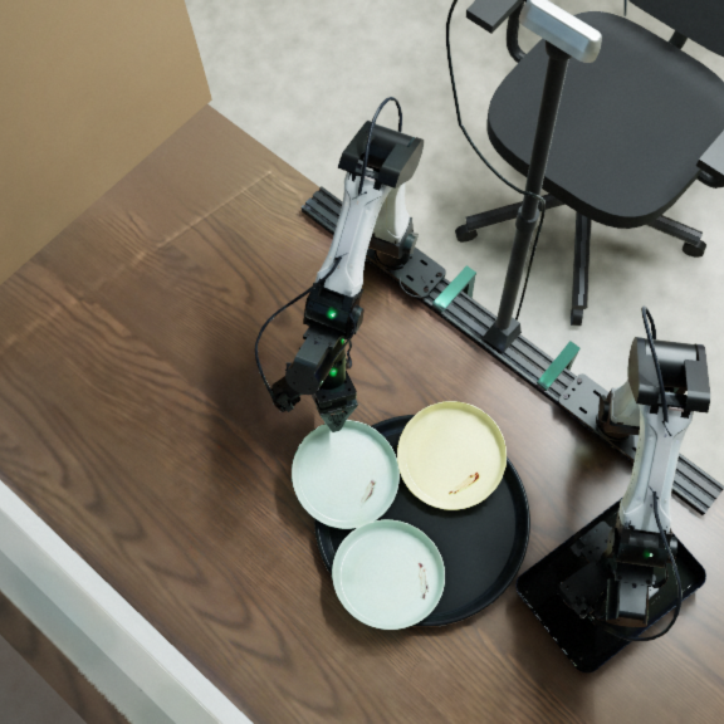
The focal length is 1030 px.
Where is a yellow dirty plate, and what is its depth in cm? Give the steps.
Position in the image: (448, 435)
Edge pixels: (413, 416), (490, 493)
Size in the image = √((490 − 413)² + (493 − 416)²) = 109 px
Physical size ≈ 18.5 cm
Distance = focal length × physical size ÷ size in the image = 1030 × 18.5 ÷ 109 = 174.8 cm
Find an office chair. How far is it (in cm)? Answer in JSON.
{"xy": [688, 122], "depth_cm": 228.6}
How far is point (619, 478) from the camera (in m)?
1.755
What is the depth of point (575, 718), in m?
1.626
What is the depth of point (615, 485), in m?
1.751
